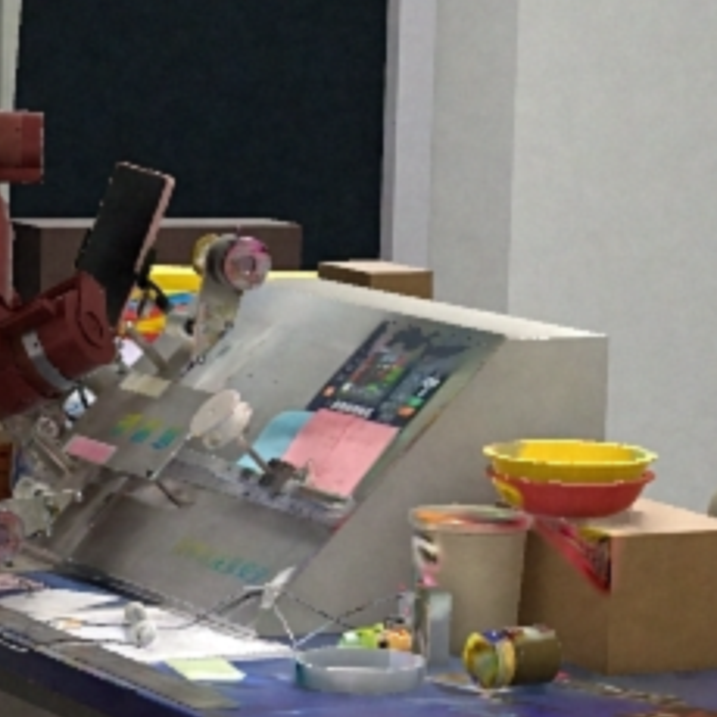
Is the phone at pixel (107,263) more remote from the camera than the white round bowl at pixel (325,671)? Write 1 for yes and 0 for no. 1
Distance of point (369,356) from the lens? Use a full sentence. The camera is separated from point (369,356) by 11.3ft.
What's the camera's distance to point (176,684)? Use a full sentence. The camera sees point (176,684) at a depth of 10.0ft.
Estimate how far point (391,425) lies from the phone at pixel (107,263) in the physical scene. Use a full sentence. The distance from the phone at pixel (107,263) to point (391,425) is 1.7ft.
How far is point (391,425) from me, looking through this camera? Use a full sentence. Looking through the camera, point (391,425) is about 10.9ft away.
